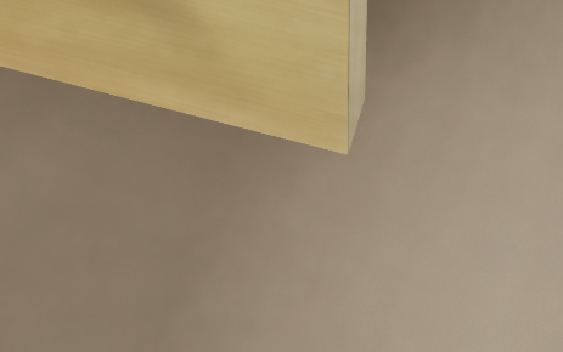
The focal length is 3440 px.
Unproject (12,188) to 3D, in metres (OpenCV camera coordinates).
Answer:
(-0.067, 0.003, 0.858)

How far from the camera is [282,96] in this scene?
660 millimetres

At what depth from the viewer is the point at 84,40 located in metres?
0.662

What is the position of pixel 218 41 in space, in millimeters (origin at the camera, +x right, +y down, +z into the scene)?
(-12, -25, 645)

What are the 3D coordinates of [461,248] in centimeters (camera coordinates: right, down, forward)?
(4.4, 1.8, 84.9)

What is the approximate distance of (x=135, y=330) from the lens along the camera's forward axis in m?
0.842

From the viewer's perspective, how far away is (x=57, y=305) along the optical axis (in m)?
0.845

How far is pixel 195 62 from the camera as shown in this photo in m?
0.657

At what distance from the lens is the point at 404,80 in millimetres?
867

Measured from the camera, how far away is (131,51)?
2.167 feet

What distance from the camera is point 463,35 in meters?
0.871

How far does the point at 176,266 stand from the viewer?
33.41 inches
